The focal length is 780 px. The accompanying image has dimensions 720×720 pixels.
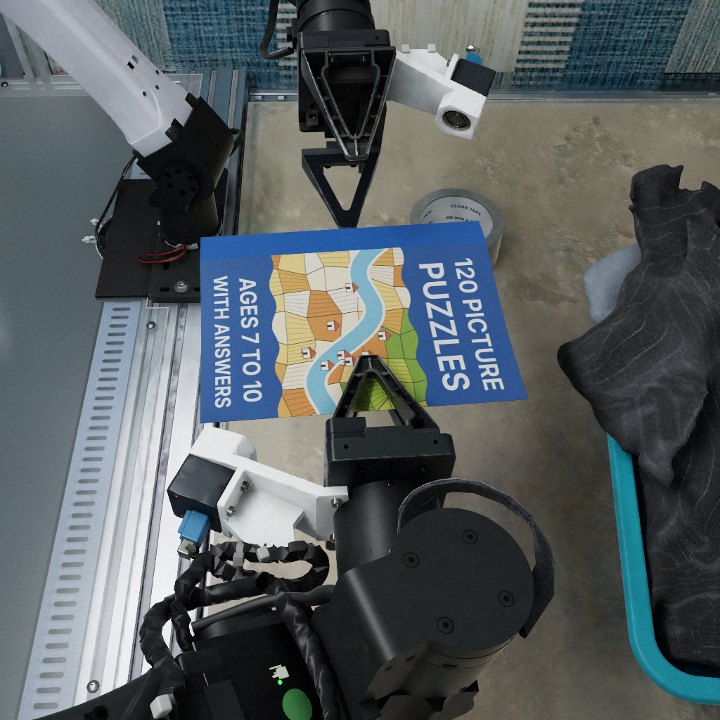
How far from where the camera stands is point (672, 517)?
555 millimetres

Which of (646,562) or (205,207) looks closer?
(646,562)

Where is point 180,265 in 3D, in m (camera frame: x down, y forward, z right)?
(-0.100, 0.827, -0.191)

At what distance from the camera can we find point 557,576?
2.119ft

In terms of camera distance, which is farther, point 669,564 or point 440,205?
point 440,205

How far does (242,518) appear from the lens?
16.04 inches

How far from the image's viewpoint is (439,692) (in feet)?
1.028

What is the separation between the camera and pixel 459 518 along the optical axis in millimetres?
310

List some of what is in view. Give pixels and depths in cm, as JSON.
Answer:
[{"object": "turquoise plastic basket", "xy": [697, 684], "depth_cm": 49.5}, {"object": "blue puzzle book", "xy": [263, 340], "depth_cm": 48.7}]

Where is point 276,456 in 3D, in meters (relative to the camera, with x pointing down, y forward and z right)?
(0.088, 0.709, -0.076)

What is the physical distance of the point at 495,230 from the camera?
815mm

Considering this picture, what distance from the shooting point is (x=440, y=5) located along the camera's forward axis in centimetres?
99.5

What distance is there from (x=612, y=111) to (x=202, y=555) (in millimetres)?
849

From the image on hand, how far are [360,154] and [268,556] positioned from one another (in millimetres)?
271

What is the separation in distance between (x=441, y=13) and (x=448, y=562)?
882 millimetres

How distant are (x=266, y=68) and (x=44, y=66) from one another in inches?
11.30

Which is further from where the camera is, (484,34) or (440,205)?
(484,34)

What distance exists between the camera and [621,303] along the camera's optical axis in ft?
2.062
